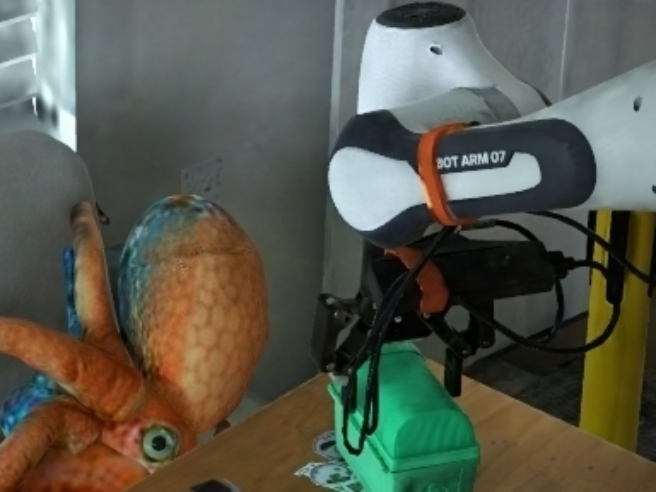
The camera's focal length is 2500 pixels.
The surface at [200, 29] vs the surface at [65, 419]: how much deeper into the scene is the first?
~0.55 metres
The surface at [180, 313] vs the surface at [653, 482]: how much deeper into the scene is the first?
~0.74 metres
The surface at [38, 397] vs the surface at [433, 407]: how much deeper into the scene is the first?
~0.80 metres
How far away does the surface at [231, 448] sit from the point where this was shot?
~2.11 metres
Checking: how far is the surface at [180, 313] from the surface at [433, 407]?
~0.88 metres
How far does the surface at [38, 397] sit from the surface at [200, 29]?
~0.72 metres
